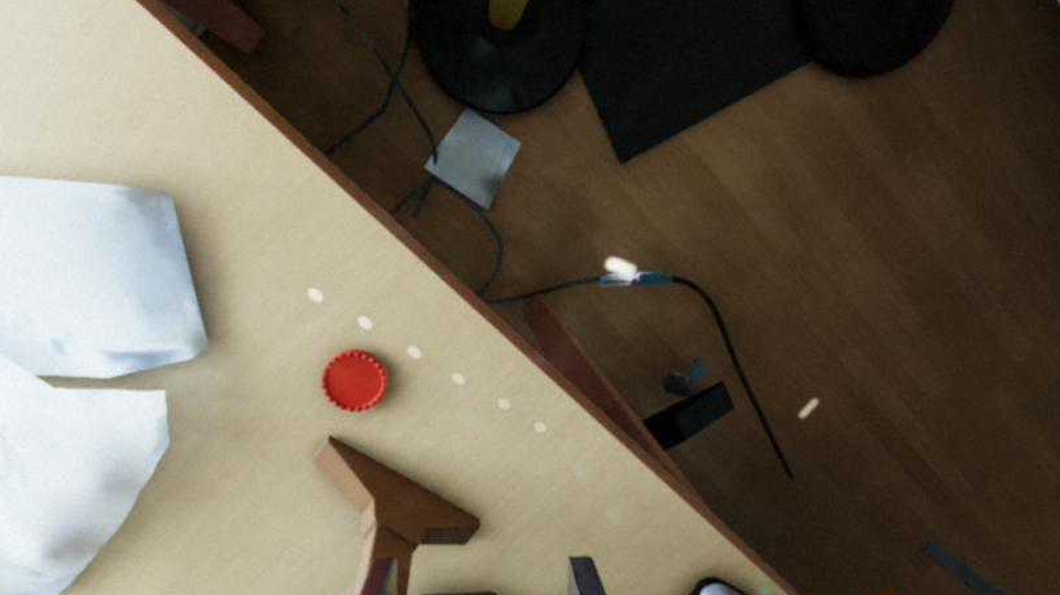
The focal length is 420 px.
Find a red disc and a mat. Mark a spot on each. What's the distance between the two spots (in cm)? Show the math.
Red disc: at (347, 374), depth ≈ 21.5 cm
Mat: at (650, 4), depth ≈ 87.4 cm
Offset in the image plane ≈ 73.3 cm
Depth offset = 87.4 − 21.5 = 65.9 cm
Distance = √(offset in the image plane² + depth offset²) = √(73.3² + 65.9²) = 98.6 cm
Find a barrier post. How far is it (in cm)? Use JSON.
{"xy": [485, 12], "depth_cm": 80.0}
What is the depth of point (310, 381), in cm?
22.0
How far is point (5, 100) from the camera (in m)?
0.183
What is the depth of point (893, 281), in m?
1.054
